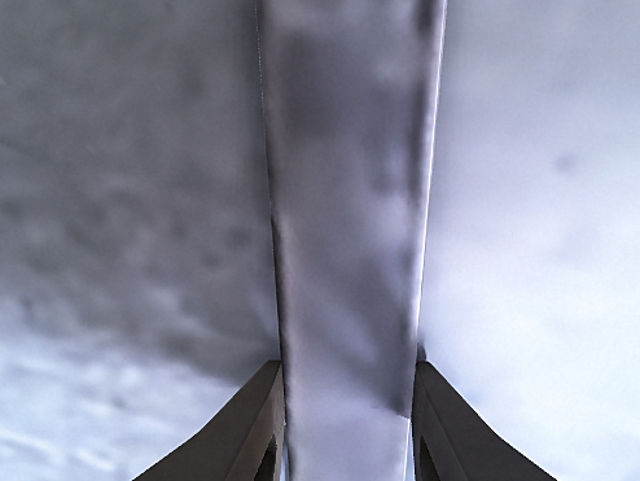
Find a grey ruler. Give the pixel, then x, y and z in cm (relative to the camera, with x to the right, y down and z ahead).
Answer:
(343,232), at (0.4, -0.1, 9.6)

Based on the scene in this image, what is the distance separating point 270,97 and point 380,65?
0.057ft

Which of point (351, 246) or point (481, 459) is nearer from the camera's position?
point (481, 459)

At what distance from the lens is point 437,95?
3.31 inches

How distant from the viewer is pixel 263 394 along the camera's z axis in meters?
0.093

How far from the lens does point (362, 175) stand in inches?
3.58

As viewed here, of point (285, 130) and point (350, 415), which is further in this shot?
point (350, 415)

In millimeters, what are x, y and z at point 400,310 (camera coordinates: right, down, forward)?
(15, 13, 103)

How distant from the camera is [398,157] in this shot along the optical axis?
3.51 inches

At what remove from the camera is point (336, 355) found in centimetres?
10.9

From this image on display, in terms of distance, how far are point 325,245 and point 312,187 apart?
1.1 cm

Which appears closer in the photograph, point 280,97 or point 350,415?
point 280,97

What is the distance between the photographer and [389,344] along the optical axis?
0.107m

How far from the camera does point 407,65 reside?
0.270ft

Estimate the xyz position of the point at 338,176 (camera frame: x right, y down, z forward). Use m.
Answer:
(0.003, -0.010, 0.091)

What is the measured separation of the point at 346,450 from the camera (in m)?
0.122

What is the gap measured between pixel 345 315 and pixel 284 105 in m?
0.041
